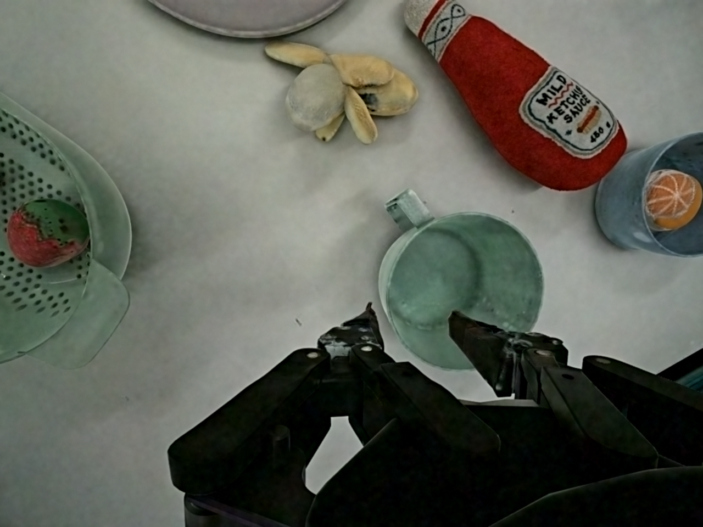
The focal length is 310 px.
Question: How far is pixel [575, 498] from where the picture was taken?
Answer: The depth is 27 mm.

Question: How far do you reckon the pinkish red berry near [35, 231] is from pixel [453, 363]?
Answer: Close to 345 mm.

Question: What's the distance to the red ketchup bottle near [541, 129] from the camera position?
Answer: That's 256 mm.

Question: Depth to the pinkish red berry near [35, 231], please.
Answer: Looks like 240 mm.

Question: How far is pixel [390, 451] away from the red ketchup bottle near [541, 129]?
Answer: Somewhere around 284 mm.

Question: is the camera less than 100 mm away from pixel [390, 451]
Answer: Yep.

